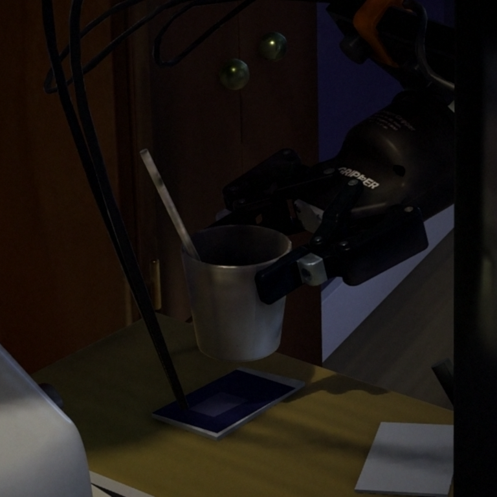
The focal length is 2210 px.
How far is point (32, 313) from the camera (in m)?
1.878
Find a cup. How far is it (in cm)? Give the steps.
Pixel: (235, 331)
Opposite edges: (236, 224), (236, 361)
Apparent size = 361 − 224 = 137 px
True size ≈ 8.9 cm
Distance = focal length × true size / apparent size = 2210 × 8.9 / 137 = 143.6 cm
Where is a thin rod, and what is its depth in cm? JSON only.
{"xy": [186, 242], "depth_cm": 134.0}
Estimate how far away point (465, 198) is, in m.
1.140
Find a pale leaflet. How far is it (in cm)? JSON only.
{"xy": [404, 468], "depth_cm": 129.3}
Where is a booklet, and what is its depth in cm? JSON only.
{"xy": [220, 397], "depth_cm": 138.4}
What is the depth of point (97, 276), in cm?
183.2
